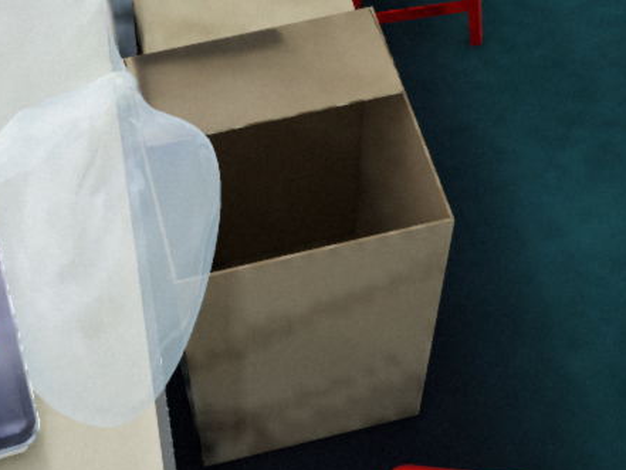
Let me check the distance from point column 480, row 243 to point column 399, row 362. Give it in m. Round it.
0.5 m
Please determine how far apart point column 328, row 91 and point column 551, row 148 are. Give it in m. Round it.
1.0 m
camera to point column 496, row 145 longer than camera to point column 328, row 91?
yes
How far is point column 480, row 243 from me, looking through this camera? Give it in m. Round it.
2.8 m
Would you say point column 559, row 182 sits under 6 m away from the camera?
yes
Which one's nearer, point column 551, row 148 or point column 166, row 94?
point column 166, row 94
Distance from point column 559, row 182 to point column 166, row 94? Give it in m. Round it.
1.1 m
